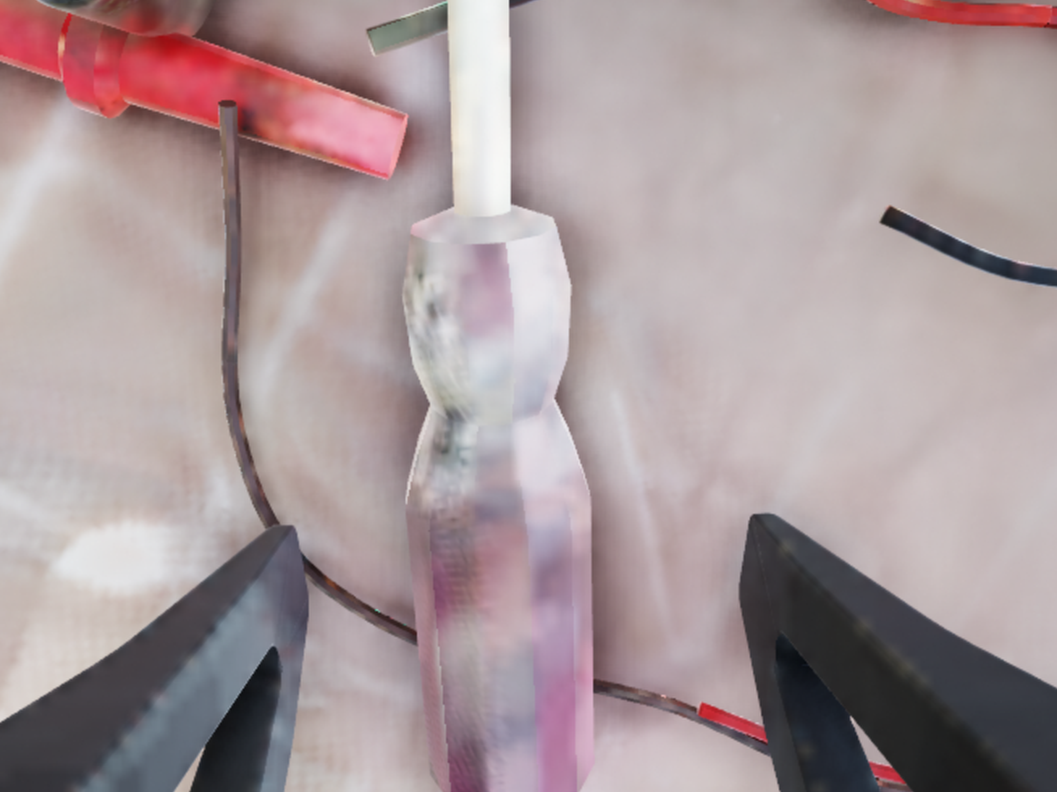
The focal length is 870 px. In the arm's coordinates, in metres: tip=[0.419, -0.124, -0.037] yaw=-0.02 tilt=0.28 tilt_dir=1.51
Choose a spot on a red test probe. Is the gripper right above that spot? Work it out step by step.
Red test probe: pixel (270, 117)
Going straight down, the gripper lands at: (519, 520)
Error right in the picture ≈ -0.028 m
Error up in the picture ≈ 0.055 m
Picture right, in the arm's axes = (cos(yaw), sin(yaw)) = (cos(-0.02), sin(-0.02)) = (1.000, -0.020)
Picture up, in the arm's axes = (-sin(yaw), cos(yaw)) = (0.020, 1.000)
Move = error right × picture right + error up × picture up = -0.028 × (1.000, -0.020) + 0.055 × (0.020, 1.000) = (-0.027, 0.056) m
Target = tip + move = (0.419, -0.124) + (-0.027, 0.056) = (0.392, -0.068) m
Length of the move = √((-0.027)² + 0.056²) = 0.062 m
Lined up (within 0.02 m)? 0.062 ≥ 0.02, so no
